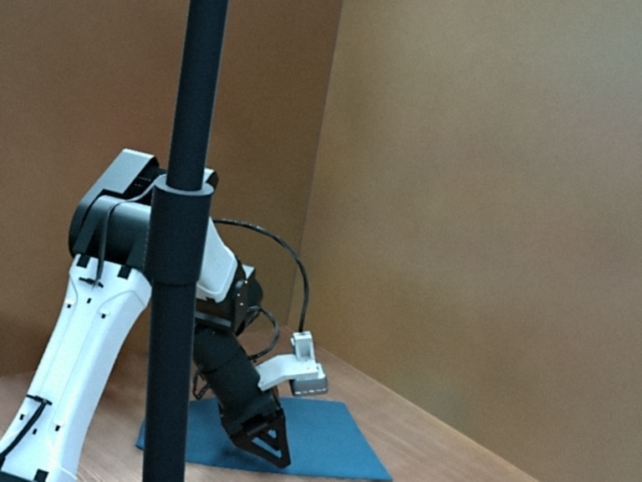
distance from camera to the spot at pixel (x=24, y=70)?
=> around 4.6 ft
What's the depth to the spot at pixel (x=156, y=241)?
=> around 2.1 ft
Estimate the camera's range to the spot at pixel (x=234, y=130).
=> around 5.4 ft
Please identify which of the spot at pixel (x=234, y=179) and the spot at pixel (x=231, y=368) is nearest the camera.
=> the spot at pixel (x=231, y=368)
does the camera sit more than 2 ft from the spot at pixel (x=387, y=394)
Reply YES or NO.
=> YES
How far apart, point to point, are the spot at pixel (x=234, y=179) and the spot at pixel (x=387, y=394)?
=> around 1.2 ft
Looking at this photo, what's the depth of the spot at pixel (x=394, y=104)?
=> around 5.4 ft
